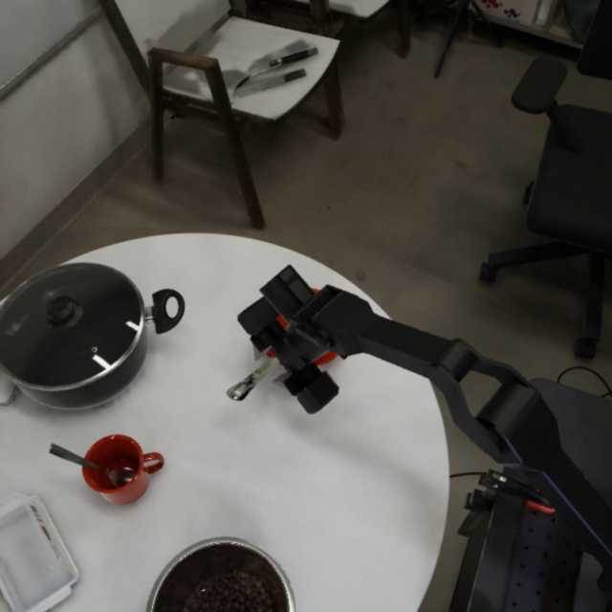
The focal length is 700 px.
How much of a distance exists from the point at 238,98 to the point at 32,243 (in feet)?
2.696

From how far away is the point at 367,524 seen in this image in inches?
42.01

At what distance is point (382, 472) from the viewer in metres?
1.111

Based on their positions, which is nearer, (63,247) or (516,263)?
(516,263)

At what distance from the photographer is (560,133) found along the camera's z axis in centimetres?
187.9

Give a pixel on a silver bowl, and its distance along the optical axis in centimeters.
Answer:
(244, 552), 98.5 centimeters

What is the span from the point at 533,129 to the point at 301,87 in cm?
99.0

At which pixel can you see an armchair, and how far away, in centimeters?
[155, 44], 212.4 centimeters

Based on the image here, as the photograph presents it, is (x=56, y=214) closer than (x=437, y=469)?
No

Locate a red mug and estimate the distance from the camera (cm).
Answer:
(112, 448), 108.9 cm

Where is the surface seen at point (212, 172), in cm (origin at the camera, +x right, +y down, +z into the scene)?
(-33.3, -47.7, 248.9)

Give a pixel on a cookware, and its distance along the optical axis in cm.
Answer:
(39, 327), 111.1 cm

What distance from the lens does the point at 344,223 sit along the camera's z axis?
2348mm

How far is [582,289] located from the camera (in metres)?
2.182

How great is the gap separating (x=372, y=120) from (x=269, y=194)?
526 millimetres

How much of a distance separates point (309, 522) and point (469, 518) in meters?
0.258

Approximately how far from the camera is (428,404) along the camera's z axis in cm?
117.5

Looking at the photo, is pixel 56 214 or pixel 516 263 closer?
pixel 516 263

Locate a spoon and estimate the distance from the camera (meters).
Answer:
[255, 376], 1.098 meters

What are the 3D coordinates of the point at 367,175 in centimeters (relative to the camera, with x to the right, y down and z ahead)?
(21.9, -46.3, 246.7)

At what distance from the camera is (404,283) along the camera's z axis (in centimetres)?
220.7

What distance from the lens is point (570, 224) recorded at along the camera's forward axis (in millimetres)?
1778
